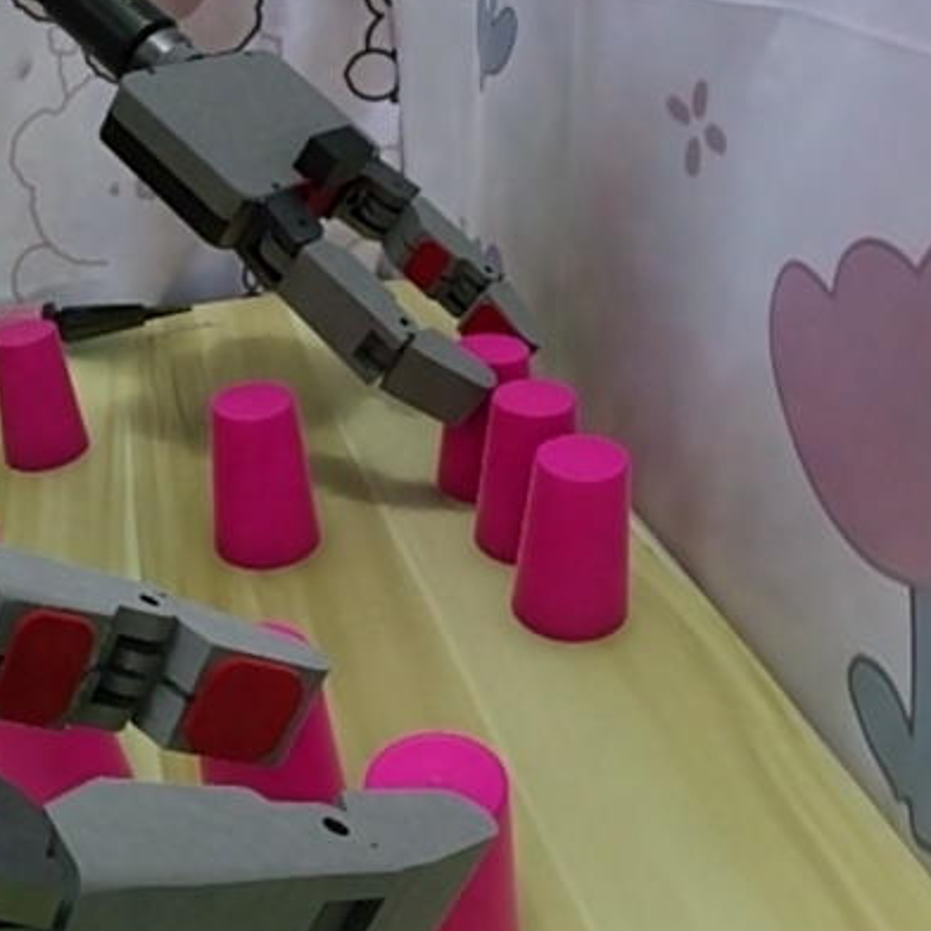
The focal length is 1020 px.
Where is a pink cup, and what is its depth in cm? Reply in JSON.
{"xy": [248, 476], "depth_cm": 50.1}
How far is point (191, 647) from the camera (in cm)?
26.0
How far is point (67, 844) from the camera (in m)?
0.143
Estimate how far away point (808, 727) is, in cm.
43.0
